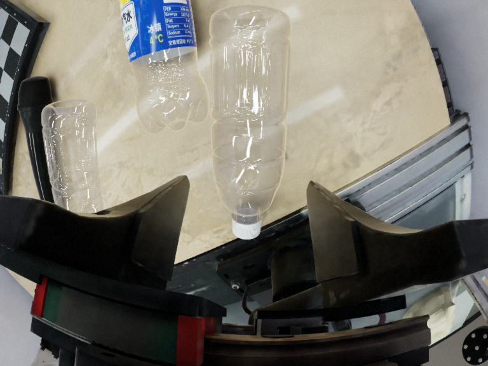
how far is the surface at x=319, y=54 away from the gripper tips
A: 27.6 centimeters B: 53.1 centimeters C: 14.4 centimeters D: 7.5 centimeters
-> C
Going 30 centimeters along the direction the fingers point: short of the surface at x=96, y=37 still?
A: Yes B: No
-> B
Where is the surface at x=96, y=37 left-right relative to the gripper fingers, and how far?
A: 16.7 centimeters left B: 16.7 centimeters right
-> A
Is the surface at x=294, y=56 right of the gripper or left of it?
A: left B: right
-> B
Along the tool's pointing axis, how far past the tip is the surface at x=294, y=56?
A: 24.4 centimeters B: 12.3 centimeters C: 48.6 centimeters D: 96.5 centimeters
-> B
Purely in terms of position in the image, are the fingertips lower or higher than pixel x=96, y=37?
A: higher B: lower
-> B
